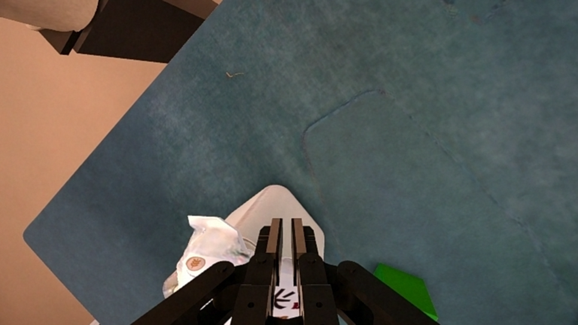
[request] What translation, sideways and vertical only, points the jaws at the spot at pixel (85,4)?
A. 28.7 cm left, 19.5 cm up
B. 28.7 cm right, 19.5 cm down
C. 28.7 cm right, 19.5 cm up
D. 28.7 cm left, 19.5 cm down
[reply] A
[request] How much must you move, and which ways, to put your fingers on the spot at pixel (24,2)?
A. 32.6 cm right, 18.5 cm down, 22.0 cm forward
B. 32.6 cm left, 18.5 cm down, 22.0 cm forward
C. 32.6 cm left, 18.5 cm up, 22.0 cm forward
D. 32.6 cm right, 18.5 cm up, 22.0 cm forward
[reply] C
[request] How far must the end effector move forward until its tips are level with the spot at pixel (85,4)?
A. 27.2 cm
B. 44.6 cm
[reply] A
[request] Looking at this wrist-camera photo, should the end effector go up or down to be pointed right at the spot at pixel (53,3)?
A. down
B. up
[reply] B
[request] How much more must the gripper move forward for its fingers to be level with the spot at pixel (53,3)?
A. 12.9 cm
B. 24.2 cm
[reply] B
